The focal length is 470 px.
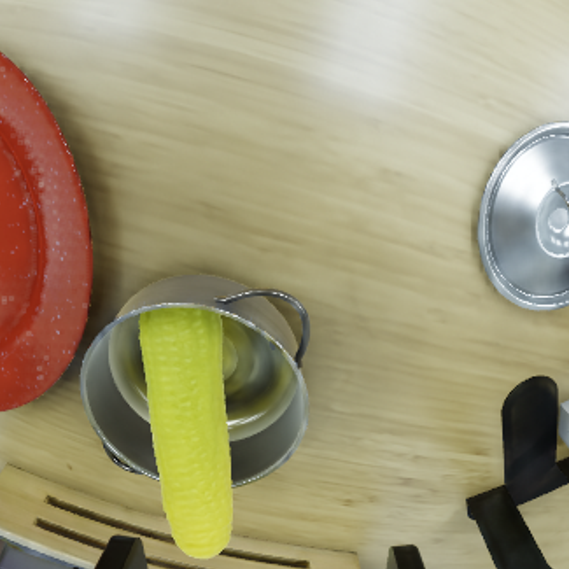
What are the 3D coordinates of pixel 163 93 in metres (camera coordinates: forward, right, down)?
(0.226, -0.065, -0.100)

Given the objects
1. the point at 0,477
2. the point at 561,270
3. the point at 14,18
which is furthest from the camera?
the point at 0,477

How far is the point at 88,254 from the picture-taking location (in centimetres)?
23.3

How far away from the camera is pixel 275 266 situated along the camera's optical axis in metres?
0.262

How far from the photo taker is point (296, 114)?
23.2cm

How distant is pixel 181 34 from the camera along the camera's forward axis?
214mm

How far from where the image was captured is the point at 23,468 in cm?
32.2

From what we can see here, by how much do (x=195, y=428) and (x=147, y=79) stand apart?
0.591 ft

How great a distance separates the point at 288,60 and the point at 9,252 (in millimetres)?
203

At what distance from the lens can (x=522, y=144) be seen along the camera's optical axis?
231 mm

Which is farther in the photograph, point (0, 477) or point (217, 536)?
point (0, 477)

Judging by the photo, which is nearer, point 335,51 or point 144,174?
point 335,51

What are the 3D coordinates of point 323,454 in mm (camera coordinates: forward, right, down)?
(313, 26, 120)

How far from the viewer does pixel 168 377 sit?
0.720ft

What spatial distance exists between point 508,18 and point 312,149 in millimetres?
139

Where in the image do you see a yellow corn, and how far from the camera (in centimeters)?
(167, 356), 22.1 centimeters

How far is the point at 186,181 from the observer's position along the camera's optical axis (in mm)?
243

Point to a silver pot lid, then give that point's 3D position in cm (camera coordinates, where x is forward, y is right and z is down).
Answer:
(552, 242), at (25.5, 16.6, -2.3)

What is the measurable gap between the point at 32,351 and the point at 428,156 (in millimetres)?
264
